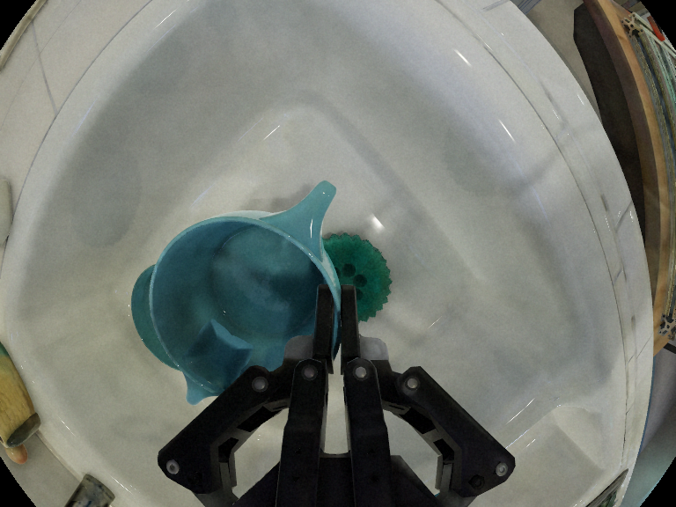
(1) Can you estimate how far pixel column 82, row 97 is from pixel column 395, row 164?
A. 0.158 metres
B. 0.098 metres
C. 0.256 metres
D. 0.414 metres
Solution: C. 0.256 metres
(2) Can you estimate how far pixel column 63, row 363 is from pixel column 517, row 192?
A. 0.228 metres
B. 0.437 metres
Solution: B. 0.437 metres
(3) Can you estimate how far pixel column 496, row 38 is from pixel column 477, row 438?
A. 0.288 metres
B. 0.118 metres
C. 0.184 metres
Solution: C. 0.184 metres
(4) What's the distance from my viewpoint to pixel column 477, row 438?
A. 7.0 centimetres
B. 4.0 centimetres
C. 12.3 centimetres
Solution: A. 7.0 centimetres
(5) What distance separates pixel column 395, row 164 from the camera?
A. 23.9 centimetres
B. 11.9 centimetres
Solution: A. 23.9 centimetres
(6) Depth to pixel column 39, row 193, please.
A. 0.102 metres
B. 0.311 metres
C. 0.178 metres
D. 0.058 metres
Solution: A. 0.102 metres
